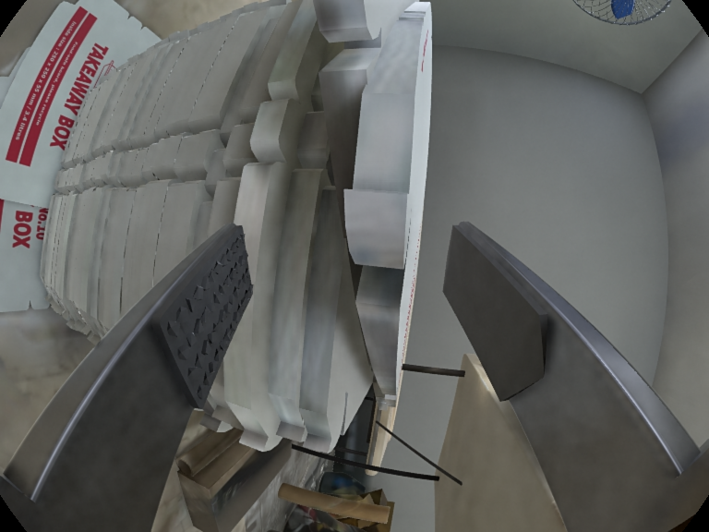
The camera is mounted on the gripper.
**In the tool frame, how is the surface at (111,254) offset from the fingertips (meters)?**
0.192 m to the left; 0.032 m down; 0.088 m forward

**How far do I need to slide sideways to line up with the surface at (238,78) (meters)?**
0.074 m to the left

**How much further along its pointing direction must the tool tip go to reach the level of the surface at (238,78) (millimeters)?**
123 mm

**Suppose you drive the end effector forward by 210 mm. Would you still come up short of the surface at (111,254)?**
No

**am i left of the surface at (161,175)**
No

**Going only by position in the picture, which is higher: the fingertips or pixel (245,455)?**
The fingertips

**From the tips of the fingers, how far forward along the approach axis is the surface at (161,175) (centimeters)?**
11.0 cm

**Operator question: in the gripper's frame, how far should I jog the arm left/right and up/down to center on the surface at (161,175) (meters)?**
0.138 m to the left; 0.020 m up

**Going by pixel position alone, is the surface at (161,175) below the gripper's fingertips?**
No

